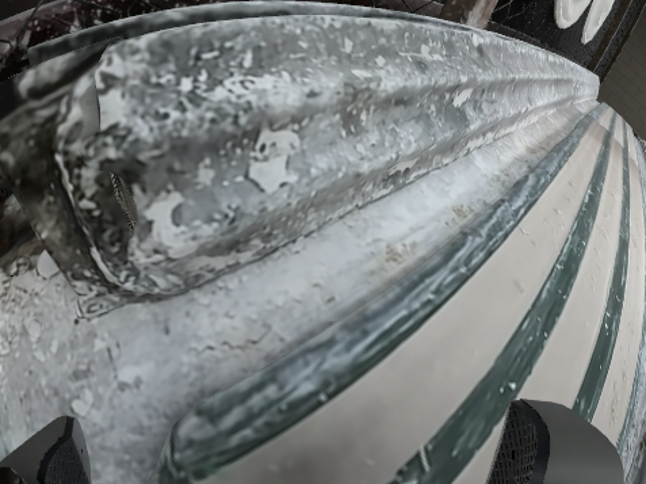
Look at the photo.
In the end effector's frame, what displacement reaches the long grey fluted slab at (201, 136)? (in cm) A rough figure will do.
left by 3 cm, up by 10 cm and forward by 3 cm

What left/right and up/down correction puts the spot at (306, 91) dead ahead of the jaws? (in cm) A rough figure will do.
right by 1 cm and up by 13 cm

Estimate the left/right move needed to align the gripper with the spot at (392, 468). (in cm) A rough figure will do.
right by 4 cm

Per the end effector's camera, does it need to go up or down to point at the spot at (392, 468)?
down

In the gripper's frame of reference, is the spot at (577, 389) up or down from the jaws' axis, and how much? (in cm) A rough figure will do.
down by 4 cm

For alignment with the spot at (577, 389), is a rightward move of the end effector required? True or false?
true

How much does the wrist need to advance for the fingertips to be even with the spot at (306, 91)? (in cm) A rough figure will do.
5 cm

